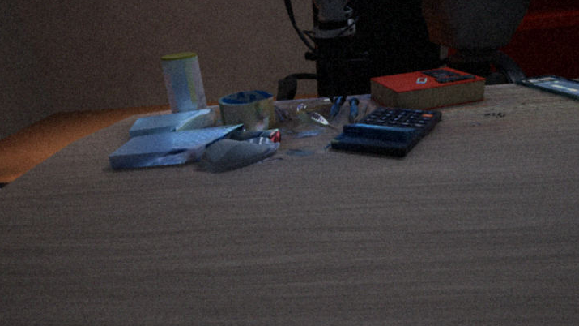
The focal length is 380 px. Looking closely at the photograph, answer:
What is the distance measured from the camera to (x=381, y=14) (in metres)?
1.269

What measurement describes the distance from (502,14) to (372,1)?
0.569m

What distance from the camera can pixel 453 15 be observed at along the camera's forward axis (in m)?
0.755

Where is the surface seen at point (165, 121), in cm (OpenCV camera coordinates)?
(-21.0, -7.1, 64.7)

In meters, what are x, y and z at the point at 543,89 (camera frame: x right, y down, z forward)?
(0.446, -0.129, 0.681)

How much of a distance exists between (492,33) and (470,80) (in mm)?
204

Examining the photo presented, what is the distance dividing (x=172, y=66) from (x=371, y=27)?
2.758 ft

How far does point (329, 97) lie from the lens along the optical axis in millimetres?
678

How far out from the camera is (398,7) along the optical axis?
4.127ft

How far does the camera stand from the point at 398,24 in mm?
1280

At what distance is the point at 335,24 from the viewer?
0.598m

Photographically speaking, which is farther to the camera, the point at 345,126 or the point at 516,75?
the point at 516,75

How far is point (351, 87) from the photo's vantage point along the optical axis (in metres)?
1.376

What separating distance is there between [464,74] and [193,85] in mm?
484

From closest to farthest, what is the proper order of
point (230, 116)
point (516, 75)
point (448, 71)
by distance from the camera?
point (230, 116) → point (448, 71) → point (516, 75)

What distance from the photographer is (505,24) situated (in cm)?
77.1

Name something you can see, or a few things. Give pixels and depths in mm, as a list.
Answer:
- black calculator [401,128]: 533 mm
- dark phone cover [435,73]: 706 mm
- red rectangular block [385,93]: 675 mm
- pale blue flat block [195,140]: 552 mm
- yellow canister [186,79]: 669 mm

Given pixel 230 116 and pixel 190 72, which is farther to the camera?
pixel 190 72
